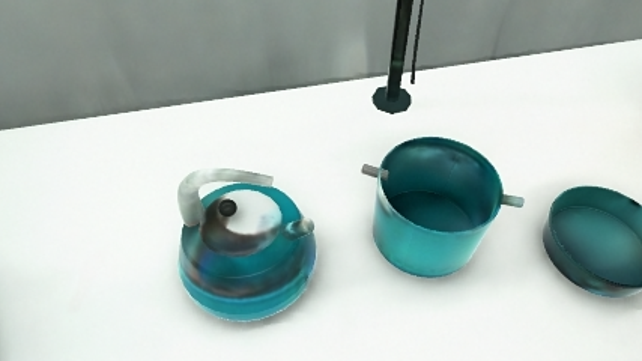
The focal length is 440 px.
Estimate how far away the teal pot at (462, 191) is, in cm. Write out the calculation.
Physical size ≈ 12.7 cm
Edge pixels: (379, 250), (477, 151)
Size in the image = √((477 − 379)² + (250 − 151)²) = 139 px
Depth = focal length × physical size ÷ size in the image = 440 × 12.7 ÷ 139 = 40.2 cm
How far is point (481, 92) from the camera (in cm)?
57.6
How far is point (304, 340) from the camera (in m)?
0.362
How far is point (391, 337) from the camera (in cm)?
36.7
